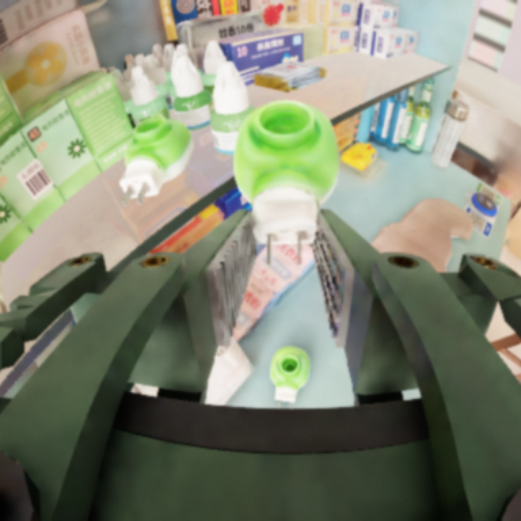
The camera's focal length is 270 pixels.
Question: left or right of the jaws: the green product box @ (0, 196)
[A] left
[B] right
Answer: [A]

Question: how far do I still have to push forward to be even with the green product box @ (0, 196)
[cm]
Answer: 2.1 centimeters

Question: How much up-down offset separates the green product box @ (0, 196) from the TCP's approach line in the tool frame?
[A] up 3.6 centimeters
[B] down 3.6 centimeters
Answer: [A]

